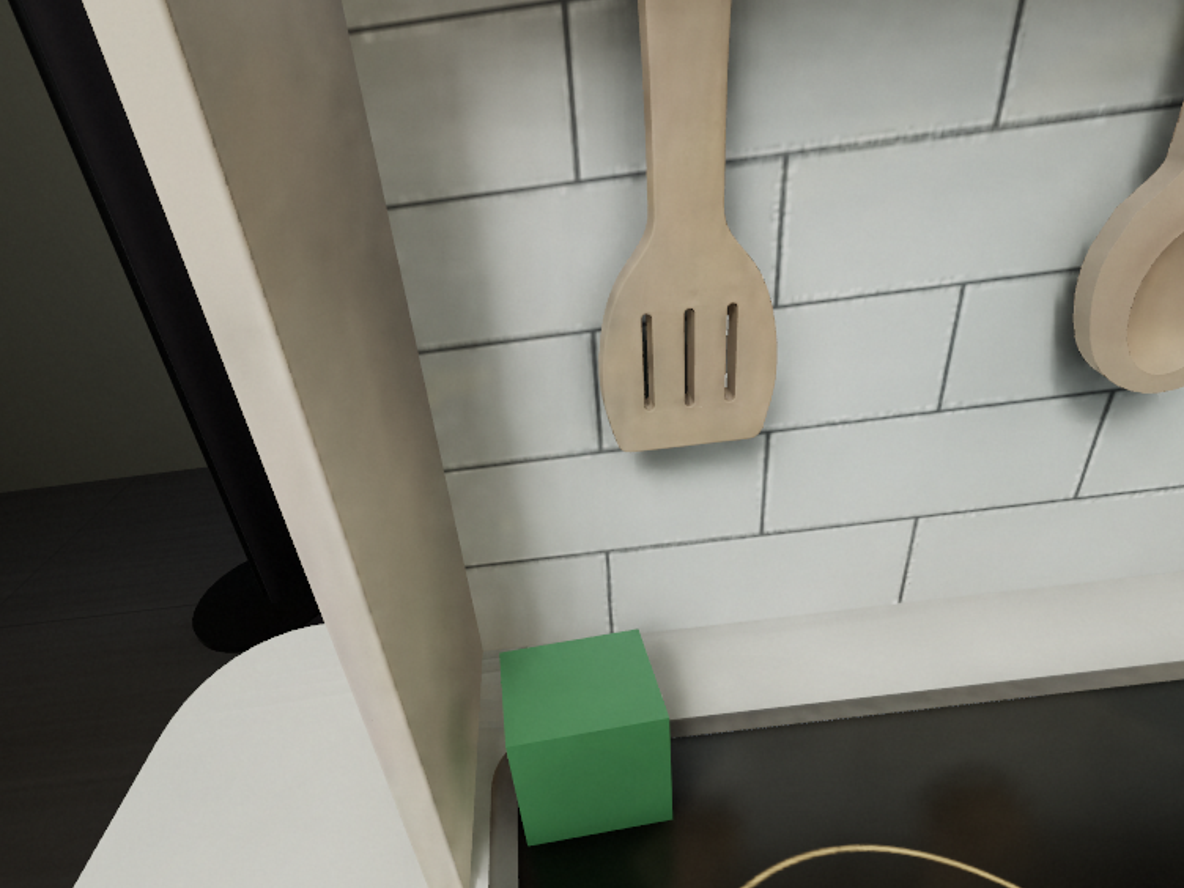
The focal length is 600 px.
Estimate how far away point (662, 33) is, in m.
0.111
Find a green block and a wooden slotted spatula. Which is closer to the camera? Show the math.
Green block: at (567, 691), depth ≈ 14.3 cm
Wooden slotted spatula: at (677, 63), depth ≈ 11.3 cm
Compare the depths: 11.3 < 14.3
Closer: wooden slotted spatula
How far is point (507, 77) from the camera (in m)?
0.135
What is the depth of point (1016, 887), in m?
0.130
